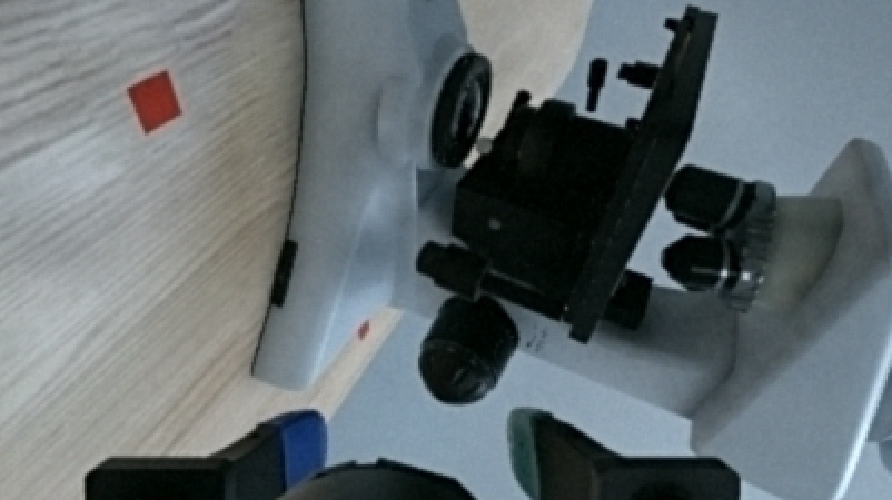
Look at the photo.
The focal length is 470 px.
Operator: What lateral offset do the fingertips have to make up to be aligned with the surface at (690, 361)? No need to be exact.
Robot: 15 cm right to line up with the surface at (690, 361).
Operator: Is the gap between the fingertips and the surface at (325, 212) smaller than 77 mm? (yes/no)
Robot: no
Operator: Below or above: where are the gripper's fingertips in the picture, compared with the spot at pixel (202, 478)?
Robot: In the picture, the gripper's fingertips are above the spot at pixel (202, 478).
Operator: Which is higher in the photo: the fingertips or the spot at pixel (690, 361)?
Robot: The spot at pixel (690, 361) is higher in the photo.
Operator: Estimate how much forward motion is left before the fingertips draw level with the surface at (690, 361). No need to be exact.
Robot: About 8 cm along the axis.
